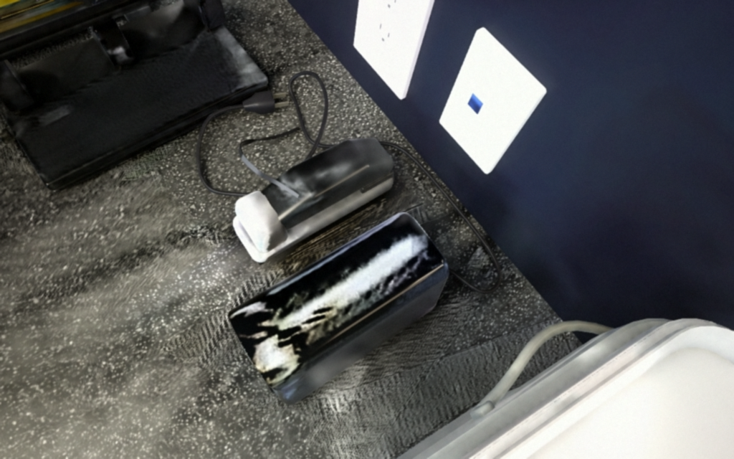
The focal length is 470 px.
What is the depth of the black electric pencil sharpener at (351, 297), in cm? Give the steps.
Physical size ~ 16.3 cm
Edge pixels: (252, 364), (433, 243)
Size in the image = sqrt((433 - 252)**2 + (364 - 243)**2) = 218 px
Depth = focal length * physical size / size in the image = 470 * 16.3 / 218 = 35.1 cm
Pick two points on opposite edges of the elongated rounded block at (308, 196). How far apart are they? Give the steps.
Physical size ~ 16.2 cm
Edge pixels: (239, 237), (386, 151)
Size in the image = sqrt((386 - 239)**2 + (237 - 151)**2) = 170 px
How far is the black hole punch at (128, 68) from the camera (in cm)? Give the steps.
Physical size ~ 24.4 cm
Edge pixels: (8, 126), (223, 24)
Size in the image = sqrt((223 - 8)**2 + (126 - 24)**2) = 238 px
Depth = focal length * physical size / size in the image = 470 * 24.4 / 238 = 48.2 cm
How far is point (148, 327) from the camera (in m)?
0.419
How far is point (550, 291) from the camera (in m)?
0.454
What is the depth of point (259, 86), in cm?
51.4
